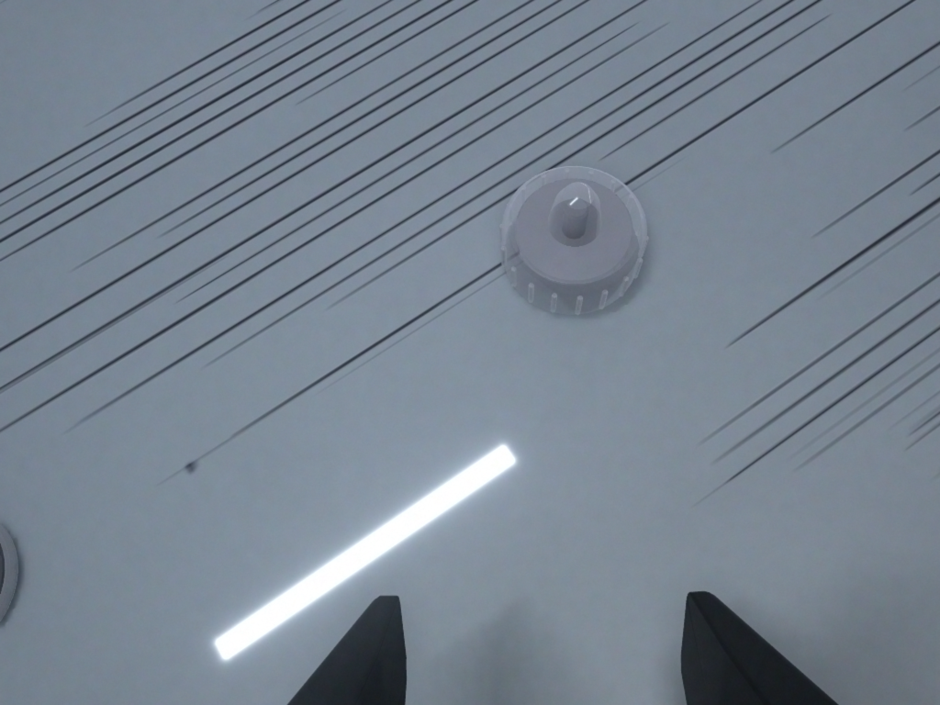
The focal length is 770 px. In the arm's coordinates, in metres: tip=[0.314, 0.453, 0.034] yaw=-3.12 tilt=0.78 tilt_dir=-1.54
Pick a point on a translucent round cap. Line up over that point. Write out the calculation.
Translucent round cap: at (551, 255)
Where the gripper would land: (536, 626)
Error right in the picture ≈ 0.006 m
Error up in the picture ≈ 0.070 m
Picture right, in the arm's axes = (cos(yaw), sin(yaw)) = (cos(-3.12), sin(-3.12)) = (-1.000, -0.022)
Picture up, in the arm's axes = (-sin(yaw), cos(yaw)) = (0.022, -1.000)
Move = error right × picture right + error up × picture up = 0.006 × (-1.000, -0.022) + 0.070 × (0.022, -1.000) = (-0.004, -0.070) m
Goal = tip + move = (0.314, 0.453) + (-0.004, -0.070) = (0.310, 0.383) m
Length of the move = √((-0.004)² + (-0.070)²) = 0.070 m
Lined up before the move (within 0.02 m)? 0.070 ≥ 0.02, so no
